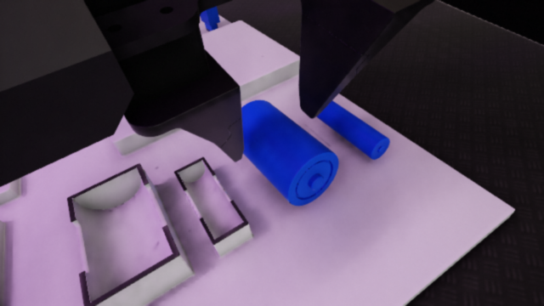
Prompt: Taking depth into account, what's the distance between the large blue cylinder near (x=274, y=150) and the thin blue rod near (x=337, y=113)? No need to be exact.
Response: 6 cm.

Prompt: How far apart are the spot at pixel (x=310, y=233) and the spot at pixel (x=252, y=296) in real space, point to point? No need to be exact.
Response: 4 cm.

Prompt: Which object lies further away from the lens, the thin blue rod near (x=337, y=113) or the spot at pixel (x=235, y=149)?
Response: The thin blue rod near (x=337, y=113).

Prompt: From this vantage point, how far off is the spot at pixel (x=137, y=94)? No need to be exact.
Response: 8 cm.

